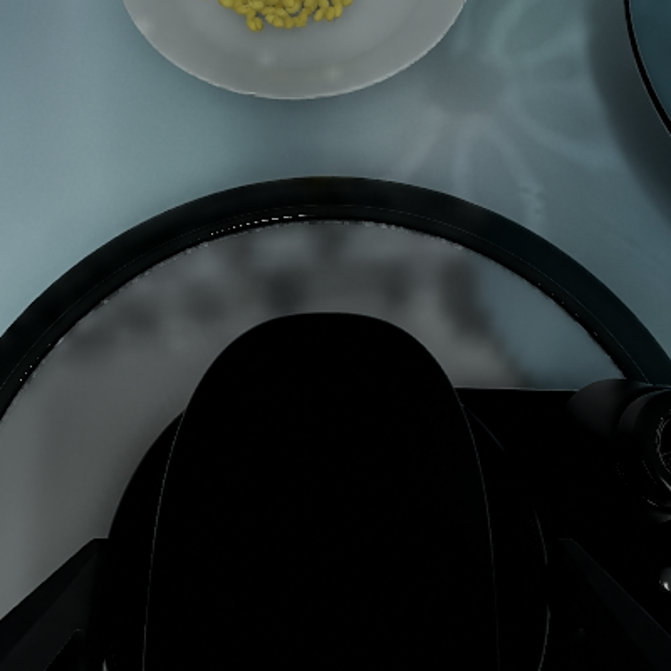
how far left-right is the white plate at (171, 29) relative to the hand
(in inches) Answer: Close to 2.7 in left.
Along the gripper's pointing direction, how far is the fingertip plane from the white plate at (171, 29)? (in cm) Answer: Around 17.6 cm forward.
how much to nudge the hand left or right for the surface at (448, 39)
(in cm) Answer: That's 4.7 cm right.
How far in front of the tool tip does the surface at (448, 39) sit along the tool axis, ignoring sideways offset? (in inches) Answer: 7.6 in forward.
